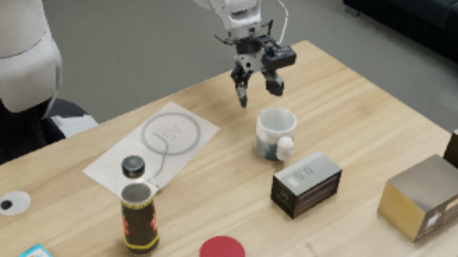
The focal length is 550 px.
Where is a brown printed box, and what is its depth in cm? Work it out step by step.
Location: (435, 206)
Opposite edges: (408, 168), (443, 224)
Size in pixels = sqrt((443 - 408)^2 + (224 - 168)^2) = 66 px
Real size: about 14.0 cm
Distance = focal length * real size / size in pixels = 550 * 14.0 / 66 = 116.7 cm
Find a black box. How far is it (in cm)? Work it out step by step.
Location: (305, 181)
Opposite edges: (274, 202), (336, 165)
Size in pixels = sqrt((336 - 274)^2 + (202 - 165)^2) = 72 px
Real size: about 15.6 cm
Distance = focal length * real size / size in pixels = 550 * 15.6 / 72 = 119.2 cm
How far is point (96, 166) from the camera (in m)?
1.278
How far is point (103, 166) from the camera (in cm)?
127.9
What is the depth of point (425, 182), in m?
1.109
